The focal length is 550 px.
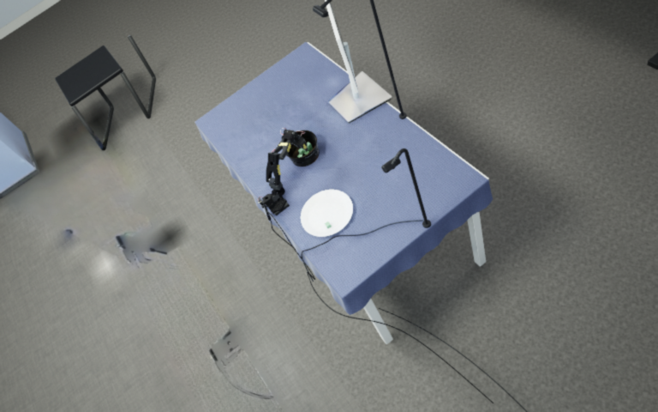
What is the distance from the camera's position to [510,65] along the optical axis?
11.960ft

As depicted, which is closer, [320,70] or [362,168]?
[362,168]

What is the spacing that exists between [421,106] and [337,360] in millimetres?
1762

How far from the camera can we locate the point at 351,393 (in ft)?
9.031

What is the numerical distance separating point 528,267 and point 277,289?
1.384 m

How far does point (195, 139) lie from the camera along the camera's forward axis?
415.1cm

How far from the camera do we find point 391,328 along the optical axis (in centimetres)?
288.1

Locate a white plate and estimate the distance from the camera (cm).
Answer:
(332, 206), 250.1 cm

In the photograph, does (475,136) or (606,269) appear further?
(475,136)

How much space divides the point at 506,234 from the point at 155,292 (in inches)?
83.91

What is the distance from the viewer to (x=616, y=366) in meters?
2.473

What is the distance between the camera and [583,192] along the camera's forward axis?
298.9 cm

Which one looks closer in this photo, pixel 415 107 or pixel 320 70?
pixel 320 70

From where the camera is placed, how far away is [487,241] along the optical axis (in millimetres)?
2995

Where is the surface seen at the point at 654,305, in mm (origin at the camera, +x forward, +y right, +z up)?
(2570, 1508, -459)

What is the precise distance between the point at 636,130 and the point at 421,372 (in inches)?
71.54

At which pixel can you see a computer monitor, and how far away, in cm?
(343, 102), 283.2 cm

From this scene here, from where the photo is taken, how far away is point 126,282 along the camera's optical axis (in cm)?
357.4

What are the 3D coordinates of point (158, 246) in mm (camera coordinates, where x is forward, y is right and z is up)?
(3664, -1125, -269)
